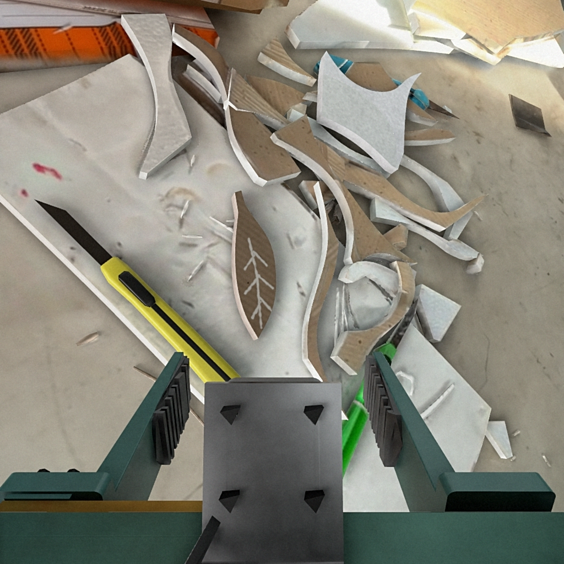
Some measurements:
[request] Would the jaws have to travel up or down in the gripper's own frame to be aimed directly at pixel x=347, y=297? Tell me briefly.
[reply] Move down.
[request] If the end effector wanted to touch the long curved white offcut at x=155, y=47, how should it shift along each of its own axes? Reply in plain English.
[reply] 9.9 centimetres to the left, 17.6 centimetres up and 19.3 centimetres forward from the fingertips.
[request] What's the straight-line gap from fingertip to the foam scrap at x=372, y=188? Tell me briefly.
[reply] The gap is 25.6 centimetres.
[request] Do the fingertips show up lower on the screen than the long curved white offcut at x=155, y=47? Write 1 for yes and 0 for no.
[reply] 1.
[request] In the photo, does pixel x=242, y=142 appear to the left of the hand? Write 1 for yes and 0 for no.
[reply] 1
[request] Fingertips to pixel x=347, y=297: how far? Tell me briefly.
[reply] The fingertips are 15.9 centimetres from pixel x=347, y=297.
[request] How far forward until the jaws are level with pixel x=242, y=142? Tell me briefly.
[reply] 17.5 centimetres or so.
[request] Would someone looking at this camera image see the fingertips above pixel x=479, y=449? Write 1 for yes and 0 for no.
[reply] 1.
